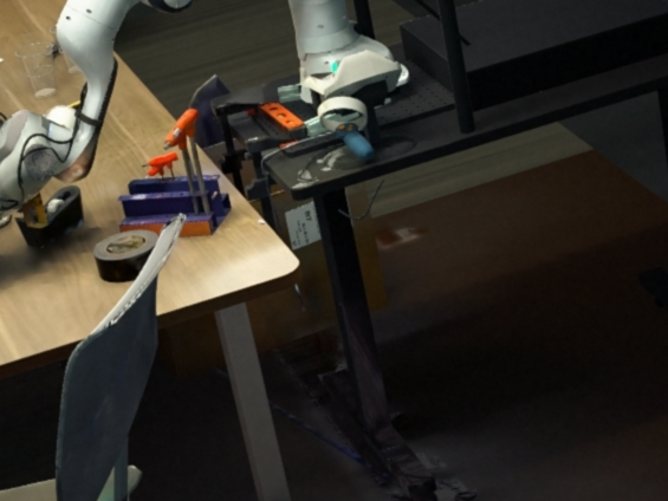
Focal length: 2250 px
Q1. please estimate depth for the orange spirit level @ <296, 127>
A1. 4.46 m

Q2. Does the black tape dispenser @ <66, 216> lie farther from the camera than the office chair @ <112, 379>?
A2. Yes

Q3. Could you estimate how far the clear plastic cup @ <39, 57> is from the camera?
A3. 5.24 m

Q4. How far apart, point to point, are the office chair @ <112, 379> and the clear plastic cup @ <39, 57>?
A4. 1.61 m

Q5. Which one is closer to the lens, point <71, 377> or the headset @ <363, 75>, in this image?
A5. Point <71, 377>

